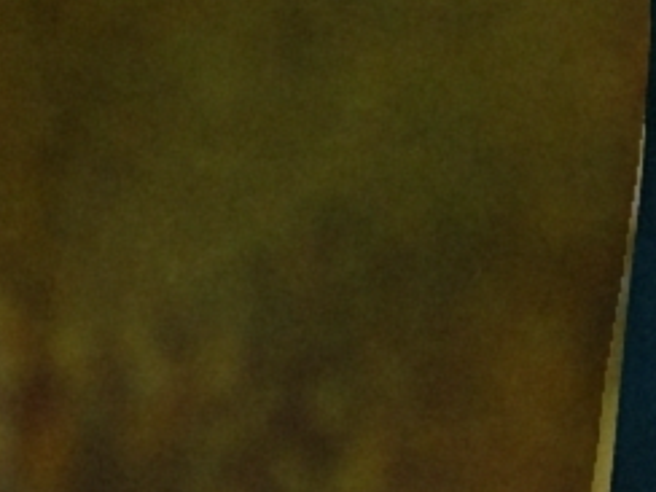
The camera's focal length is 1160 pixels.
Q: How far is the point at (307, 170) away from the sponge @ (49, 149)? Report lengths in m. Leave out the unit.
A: 0.016
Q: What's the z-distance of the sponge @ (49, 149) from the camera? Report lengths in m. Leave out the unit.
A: 0.070
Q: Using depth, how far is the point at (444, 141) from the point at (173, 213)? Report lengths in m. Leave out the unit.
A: 0.017
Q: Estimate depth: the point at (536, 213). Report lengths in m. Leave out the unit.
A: 0.072
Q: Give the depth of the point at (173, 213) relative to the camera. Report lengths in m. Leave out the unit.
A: 0.071
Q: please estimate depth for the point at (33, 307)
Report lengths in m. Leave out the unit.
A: 0.071
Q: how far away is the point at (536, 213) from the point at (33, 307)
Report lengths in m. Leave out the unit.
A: 0.032
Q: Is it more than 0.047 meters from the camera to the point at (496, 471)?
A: Yep.
